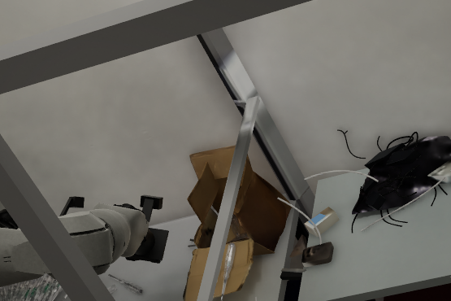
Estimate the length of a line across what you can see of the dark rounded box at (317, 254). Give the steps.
True span ≈ 6.9 cm
Edges: (301, 259), (332, 251)
Span in pixels = √((332 − 301)² + (259 − 251)²) = 32 px
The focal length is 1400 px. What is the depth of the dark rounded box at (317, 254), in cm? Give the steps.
Depth = focal length × true span / span in pixels = 1400 × 6.9 / 32 = 301.9 cm
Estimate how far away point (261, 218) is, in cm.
303.6
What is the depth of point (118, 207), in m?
2.71
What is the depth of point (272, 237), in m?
3.05
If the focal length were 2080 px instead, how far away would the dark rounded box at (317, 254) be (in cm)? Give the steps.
Depth = focal length × true span / span in pixels = 2080 × 6.9 / 32 = 448.5 cm
